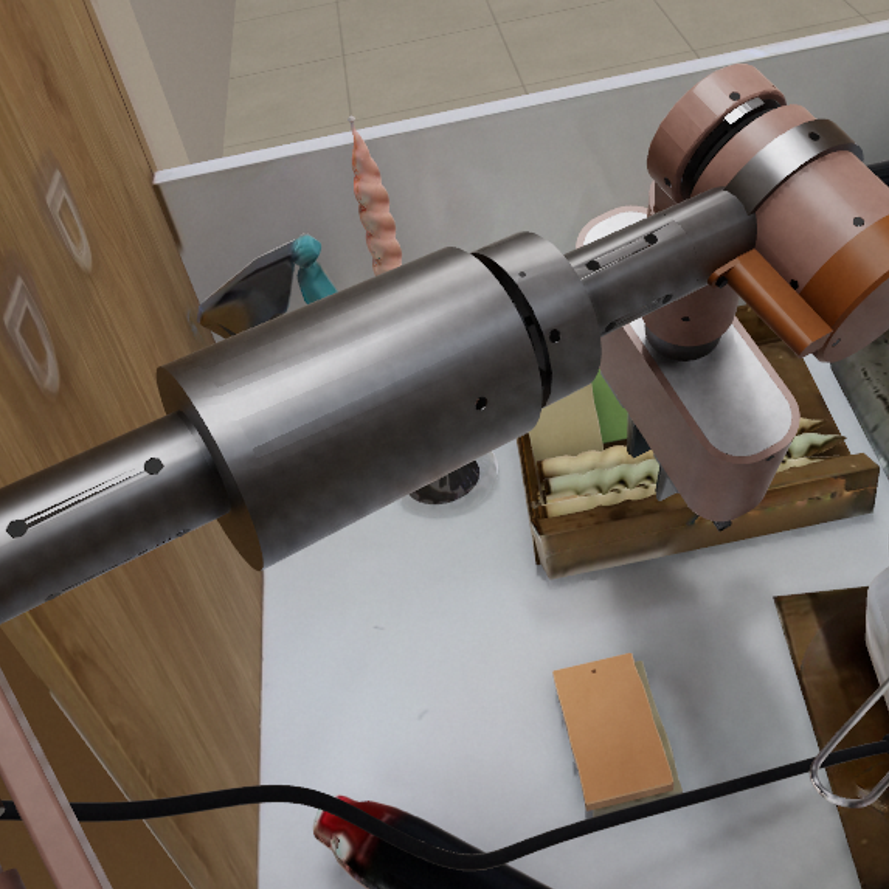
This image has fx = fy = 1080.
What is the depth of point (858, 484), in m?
0.704
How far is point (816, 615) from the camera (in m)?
0.667
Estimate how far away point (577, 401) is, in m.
0.746
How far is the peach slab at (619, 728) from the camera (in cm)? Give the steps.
Real span ~ 4.9 cm
Edges: (569, 741), (652, 720)
Span in pixels = sqrt((652 - 569)**2 + (741 - 720)**2) = 86 px
Distance = focal length * real span / span in pixels = 1080 * 4.9 / 86 = 61.5 cm
